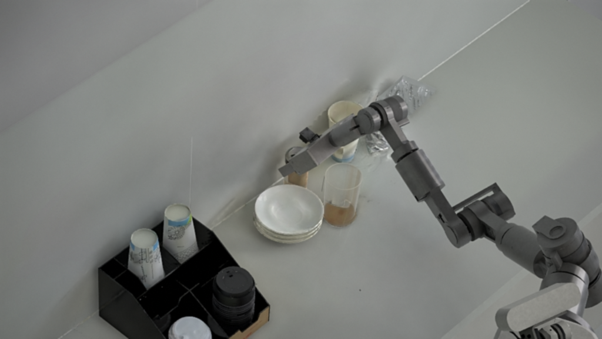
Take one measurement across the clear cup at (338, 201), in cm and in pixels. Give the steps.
Actual size ≈ 14.9 cm
Edge pixels: (334, 226), (345, 163)
Size in pixels = √((345 - 334)² + (226 - 163)²) = 64 px
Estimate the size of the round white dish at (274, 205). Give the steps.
Actual size ≈ 15.9 cm
Edge pixels: (254, 209), (323, 209)
Size in pixels = 323 - 254 = 69 px
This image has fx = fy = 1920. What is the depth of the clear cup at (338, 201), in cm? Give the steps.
Distance from the camera = focal length · actual size / size in pixels = 1920 · 14.9 / 64 = 447.0 cm
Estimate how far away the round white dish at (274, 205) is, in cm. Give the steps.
Distance from the camera = focal length · actual size / size in pixels = 1920 · 15.9 / 69 = 442.4 cm
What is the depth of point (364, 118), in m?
4.15
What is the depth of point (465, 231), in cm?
408.8
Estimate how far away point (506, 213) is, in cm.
411.2
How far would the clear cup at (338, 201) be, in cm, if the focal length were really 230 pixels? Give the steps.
Distance from the camera = focal length · actual size / size in pixels = 230 · 14.9 / 64 = 53.5 cm
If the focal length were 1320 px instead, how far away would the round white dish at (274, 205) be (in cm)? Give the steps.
Distance from the camera = focal length · actual size / size in pixels = 1320 · 15.9 / 69 = 304.2 cm
